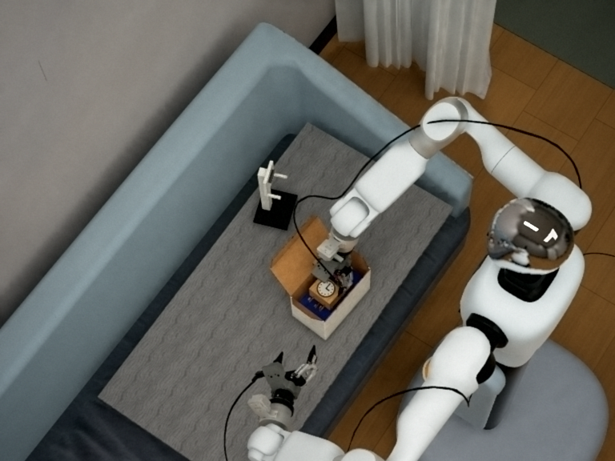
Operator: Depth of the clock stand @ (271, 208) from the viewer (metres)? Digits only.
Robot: 3.64
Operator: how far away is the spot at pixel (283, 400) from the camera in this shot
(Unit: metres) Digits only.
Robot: 3.05
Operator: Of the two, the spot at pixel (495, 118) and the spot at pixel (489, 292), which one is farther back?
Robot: spot at pixel (495, 118)
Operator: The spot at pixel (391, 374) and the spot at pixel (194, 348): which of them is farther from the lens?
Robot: spot at pixel (391, 374)
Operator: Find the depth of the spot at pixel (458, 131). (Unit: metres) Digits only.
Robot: 3.01
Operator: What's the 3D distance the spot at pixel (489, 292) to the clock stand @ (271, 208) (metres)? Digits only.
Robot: 0.98
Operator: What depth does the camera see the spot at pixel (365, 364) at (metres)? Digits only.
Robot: 3.58
